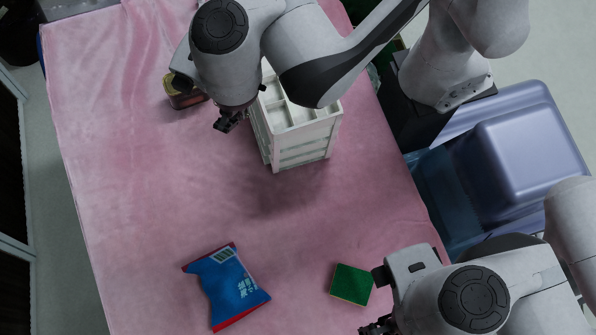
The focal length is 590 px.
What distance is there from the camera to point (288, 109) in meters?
1.103

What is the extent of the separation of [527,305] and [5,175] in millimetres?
1652

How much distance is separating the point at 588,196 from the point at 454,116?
0.852 m

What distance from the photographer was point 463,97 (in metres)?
1.374

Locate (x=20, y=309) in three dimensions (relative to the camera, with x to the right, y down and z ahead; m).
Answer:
(-0.832, 0.424, 1.774)

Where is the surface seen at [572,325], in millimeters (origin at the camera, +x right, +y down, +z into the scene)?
(292, 168, 631)

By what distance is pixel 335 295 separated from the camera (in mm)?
1203

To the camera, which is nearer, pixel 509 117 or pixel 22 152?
pixel 509 117

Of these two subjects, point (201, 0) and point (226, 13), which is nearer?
point (226, 13)

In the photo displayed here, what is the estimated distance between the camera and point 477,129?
4.425 feet

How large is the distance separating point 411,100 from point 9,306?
49.88 inches

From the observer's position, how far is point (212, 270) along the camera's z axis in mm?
1191

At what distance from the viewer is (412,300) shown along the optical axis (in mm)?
682

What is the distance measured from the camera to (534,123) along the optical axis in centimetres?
134.4

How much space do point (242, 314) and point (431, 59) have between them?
25.54 inches

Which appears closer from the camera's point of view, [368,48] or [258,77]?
[368,48]

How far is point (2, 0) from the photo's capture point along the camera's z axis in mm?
2026
